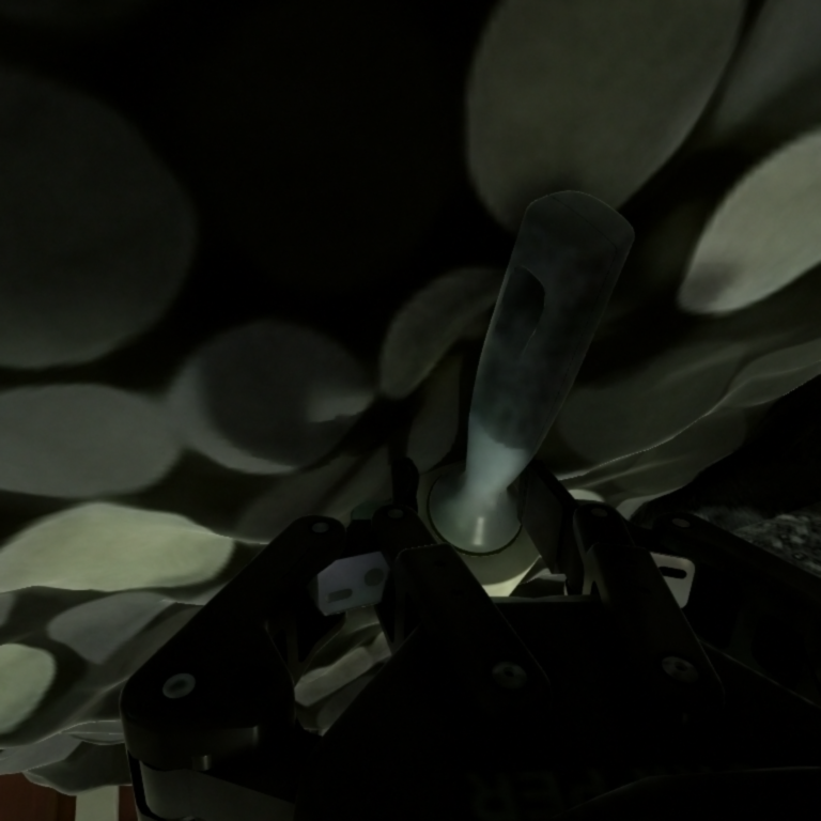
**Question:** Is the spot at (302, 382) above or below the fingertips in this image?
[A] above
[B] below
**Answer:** [A]

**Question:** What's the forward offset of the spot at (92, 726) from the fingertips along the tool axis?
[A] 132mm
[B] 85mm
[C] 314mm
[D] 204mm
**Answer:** [A]

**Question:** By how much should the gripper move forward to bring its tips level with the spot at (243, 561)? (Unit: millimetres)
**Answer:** 25mm

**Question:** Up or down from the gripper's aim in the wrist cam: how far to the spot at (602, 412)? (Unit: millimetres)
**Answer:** up by 19mm

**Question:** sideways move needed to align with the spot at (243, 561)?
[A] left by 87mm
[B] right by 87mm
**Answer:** [A]

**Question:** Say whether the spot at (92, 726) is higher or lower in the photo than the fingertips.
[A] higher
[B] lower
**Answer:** [B]

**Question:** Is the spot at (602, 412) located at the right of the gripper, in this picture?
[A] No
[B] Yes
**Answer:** [B]

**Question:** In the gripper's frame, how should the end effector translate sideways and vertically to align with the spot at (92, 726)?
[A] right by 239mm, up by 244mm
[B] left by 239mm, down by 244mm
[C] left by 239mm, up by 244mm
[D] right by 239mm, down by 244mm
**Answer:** [B]

